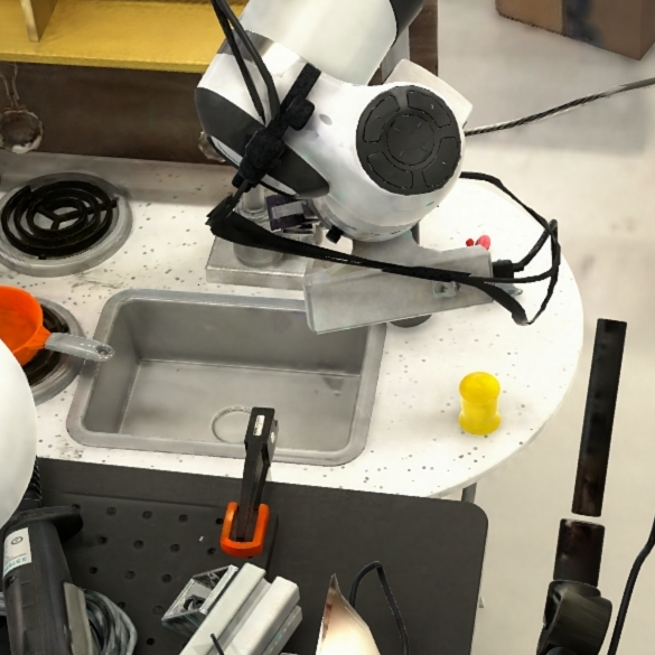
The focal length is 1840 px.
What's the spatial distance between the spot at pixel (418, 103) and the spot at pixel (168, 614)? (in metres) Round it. 0.4 metres
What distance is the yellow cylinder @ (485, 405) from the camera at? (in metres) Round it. 1.5 metres
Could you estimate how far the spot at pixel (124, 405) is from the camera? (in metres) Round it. 1.6 metres
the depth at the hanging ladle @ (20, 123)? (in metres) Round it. 1.7 metres
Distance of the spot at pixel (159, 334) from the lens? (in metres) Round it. 1.7 metres
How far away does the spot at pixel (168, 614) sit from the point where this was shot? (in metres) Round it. 1.2 metres
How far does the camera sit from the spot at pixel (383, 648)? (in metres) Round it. 1.2 metres
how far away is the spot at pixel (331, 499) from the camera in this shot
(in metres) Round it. 1.3 metres
